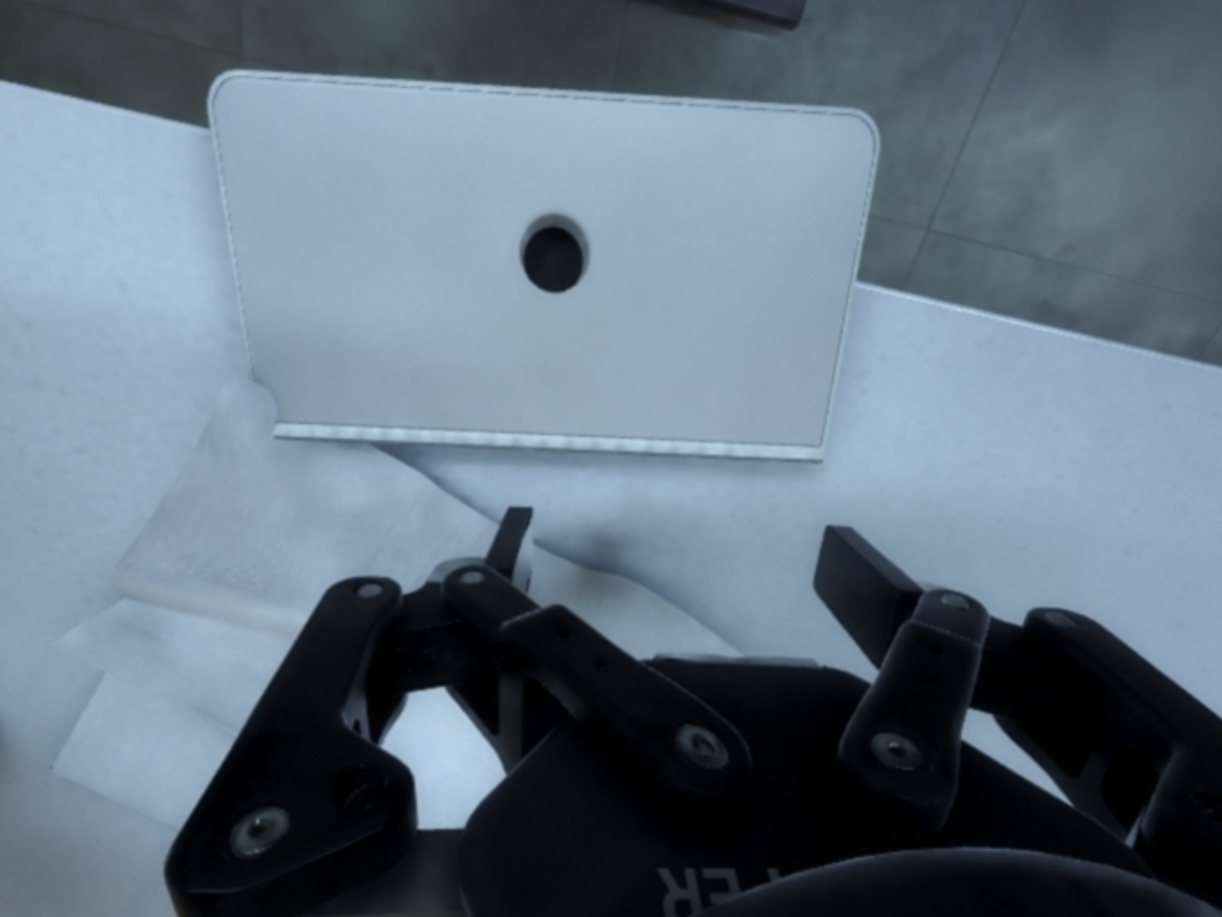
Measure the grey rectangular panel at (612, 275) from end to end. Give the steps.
Real size ≈ 17.6 cm
Opposite edges: (230, 252), (853, 291)
Apparent size = √((853 - 230)² + (291 - 252)²) = 624 px
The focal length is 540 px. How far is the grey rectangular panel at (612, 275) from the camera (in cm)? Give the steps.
Distance from the camera = focal length × real size / apparent size = 540 × 17.6 / 624 = 15.2 cm
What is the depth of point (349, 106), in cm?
14.0
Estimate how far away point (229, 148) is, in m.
0.142
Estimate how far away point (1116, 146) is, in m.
0.896
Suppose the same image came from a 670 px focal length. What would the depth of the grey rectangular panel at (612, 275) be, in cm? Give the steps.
Distance from the camera = focal length × real size / apparent size = 670 × 17.6 / 624 = 18.9 cm
